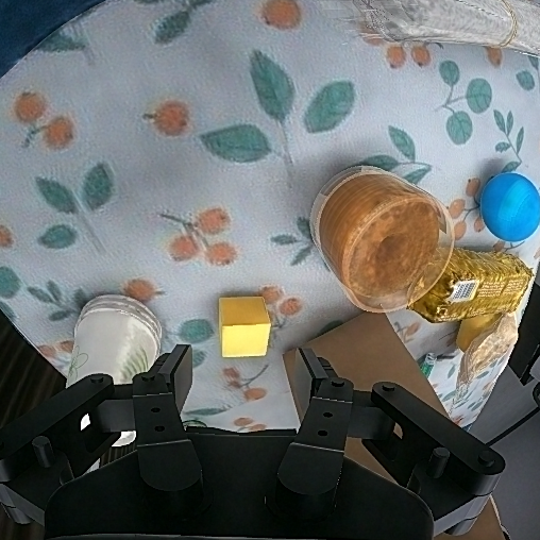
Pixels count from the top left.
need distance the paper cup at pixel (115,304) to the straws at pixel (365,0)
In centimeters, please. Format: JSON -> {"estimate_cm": 26}
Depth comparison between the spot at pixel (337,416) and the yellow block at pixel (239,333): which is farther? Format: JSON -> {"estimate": "yellow block at pixel (239,333)"}
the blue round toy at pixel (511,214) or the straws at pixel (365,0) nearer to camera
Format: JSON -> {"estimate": "straws"}
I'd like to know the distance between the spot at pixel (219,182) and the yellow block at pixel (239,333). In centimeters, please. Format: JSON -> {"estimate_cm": 11}
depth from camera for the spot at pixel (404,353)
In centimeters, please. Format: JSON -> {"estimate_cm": 24}
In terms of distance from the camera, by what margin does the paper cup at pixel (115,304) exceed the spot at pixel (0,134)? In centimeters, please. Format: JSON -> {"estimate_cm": 8}
